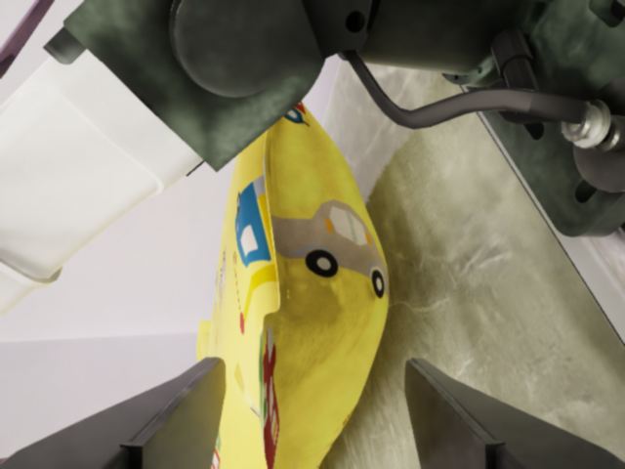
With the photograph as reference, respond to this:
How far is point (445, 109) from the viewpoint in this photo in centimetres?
13.8

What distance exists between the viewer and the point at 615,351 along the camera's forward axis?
160 millimetres

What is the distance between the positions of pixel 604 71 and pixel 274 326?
0.137 metres

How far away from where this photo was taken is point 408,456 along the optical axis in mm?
301

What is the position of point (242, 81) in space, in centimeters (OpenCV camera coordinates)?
(-2.0, -4.4, 14.0)

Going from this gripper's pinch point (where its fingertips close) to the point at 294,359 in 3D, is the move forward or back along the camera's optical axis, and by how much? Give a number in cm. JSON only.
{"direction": "forward", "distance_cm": 3.8}

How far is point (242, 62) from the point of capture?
0.451ft

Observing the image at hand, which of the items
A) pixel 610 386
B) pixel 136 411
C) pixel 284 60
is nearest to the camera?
pixel 136 411

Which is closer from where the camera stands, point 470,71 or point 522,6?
point 522,6

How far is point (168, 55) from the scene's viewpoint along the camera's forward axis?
146 millimetres

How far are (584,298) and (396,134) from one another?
0.183 meters

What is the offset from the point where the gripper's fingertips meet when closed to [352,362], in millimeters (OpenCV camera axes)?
(20, 12, 93)

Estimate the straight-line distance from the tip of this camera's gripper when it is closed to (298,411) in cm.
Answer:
7.4

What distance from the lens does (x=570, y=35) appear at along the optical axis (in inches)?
5.97

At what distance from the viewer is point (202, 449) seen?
13.3 cm

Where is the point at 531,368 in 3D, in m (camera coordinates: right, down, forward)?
(0.090, 0.055, 0.198)

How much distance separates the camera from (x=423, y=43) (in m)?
0.167

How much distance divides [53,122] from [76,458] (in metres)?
0.108

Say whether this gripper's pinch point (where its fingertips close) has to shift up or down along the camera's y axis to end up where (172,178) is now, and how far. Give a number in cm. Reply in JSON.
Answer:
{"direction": "up", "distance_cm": 7.5}

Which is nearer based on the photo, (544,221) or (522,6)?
(522,6)

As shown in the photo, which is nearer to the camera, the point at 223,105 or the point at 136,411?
the point at 136,411

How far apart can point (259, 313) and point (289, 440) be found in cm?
8.7

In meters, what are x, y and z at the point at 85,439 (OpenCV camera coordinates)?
(-0.045, 0.040, 0.095)

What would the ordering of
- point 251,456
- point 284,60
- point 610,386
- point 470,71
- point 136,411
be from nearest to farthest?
point 136,411, point 284,60, point 610,386, point 470,71, point 251,456

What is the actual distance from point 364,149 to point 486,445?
0.309m

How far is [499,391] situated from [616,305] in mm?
70

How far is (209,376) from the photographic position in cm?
14.0
